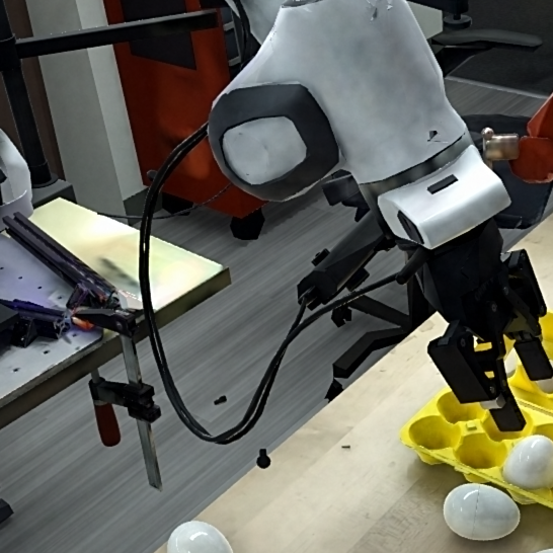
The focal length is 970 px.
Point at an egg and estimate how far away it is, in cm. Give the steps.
Pixel: (521, 467)
Endpoints: (531, 435), (531, 490)
Size in pixels = 490 - 435 = 55 px
Actual size: about 4.5 cm
Depth = focal length * actual size / size in pixels = 970 * 4.5 / 55 = 79.4 cm
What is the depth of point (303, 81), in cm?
65.3
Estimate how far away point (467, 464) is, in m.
0.869
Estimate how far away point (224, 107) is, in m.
0.683
